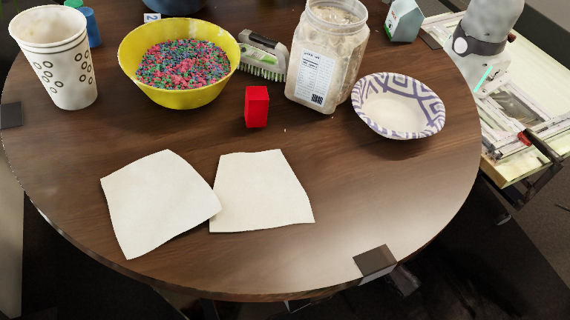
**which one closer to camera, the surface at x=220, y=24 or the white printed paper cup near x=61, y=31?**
the white printed paper cup near x=61, y=31

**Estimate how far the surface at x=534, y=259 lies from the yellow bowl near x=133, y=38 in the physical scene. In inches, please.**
73.9 inches

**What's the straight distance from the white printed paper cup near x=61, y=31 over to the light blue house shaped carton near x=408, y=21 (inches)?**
23.0 inches

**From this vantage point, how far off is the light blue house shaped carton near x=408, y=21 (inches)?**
30.2 inches

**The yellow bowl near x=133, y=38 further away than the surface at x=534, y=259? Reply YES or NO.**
NO

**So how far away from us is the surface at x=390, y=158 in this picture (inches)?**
24.0 inches

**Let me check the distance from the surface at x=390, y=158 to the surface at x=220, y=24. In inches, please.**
16.2 inches

